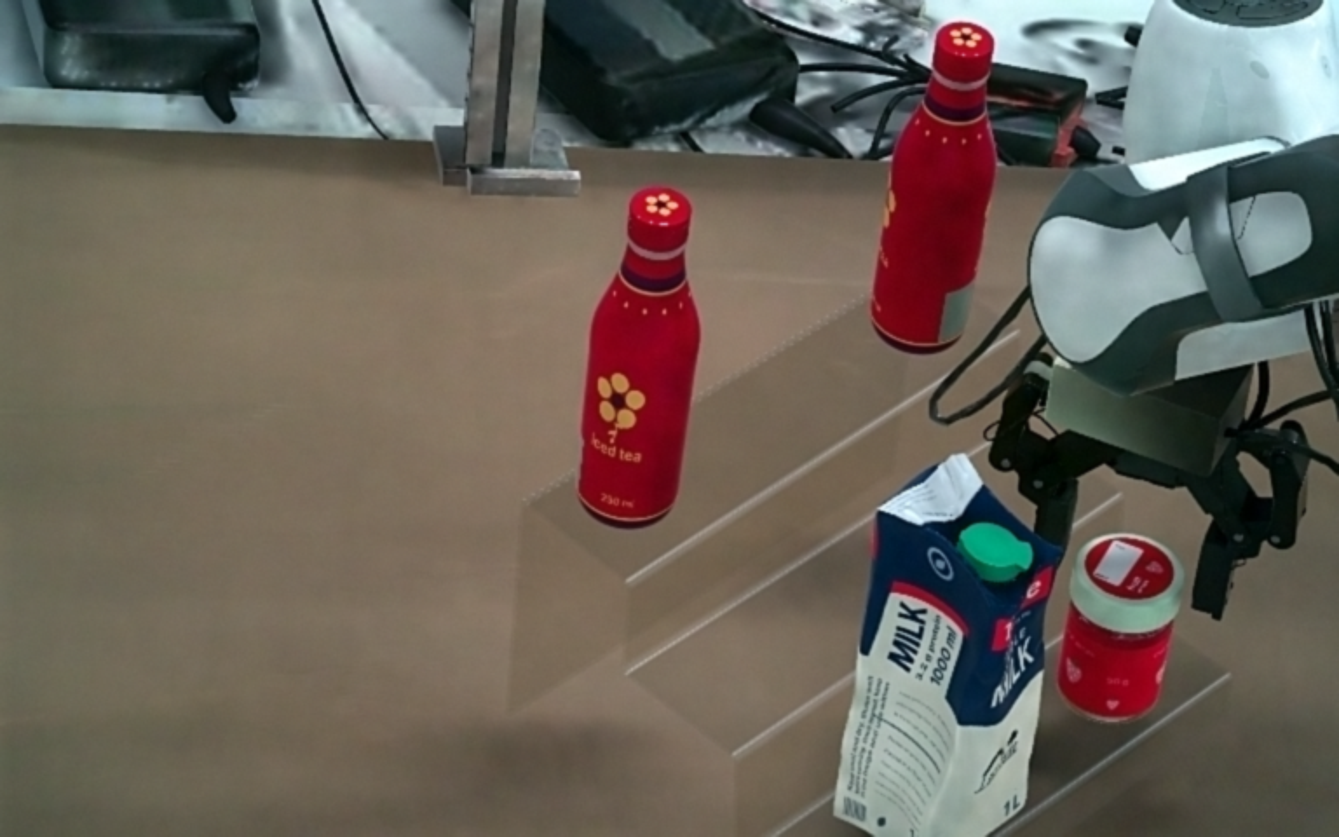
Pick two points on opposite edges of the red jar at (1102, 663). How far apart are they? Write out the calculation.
True span ≈ 5.2 cm
Edges: (1060, 655), (1162, 676)
Span in the image = √((1162 − 1060)² + (676 − 655)²) = 104 px
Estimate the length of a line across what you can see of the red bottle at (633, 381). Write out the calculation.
True span ≈ 5.0 cm
Edges: (585, 375), (692, 390)
Span in the image = √((692 − 585)² + (390 − 375)²) = 108 px
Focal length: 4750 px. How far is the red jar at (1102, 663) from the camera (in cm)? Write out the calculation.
Depth = focal length × true span / span in the image = 4750 × 5.2 / 104 = 237.5 cm
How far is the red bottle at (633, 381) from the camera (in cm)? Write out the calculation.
Depth = focal length × true span / span in the image = 4750 × 5.0 / 108 = 219.9 cm
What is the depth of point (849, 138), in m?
2.797
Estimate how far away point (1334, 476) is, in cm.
258.4
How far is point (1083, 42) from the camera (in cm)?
288.8
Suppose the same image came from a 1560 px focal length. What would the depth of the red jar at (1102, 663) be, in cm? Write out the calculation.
Depth = focal length × true span / span in the image = 1560 × 5.2 / 104 = 78.0 cm
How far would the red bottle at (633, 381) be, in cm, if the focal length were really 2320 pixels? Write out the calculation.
Depth = focal length × true span / span in the image = 2320 × 5.0 / 108 = 107.4 cm
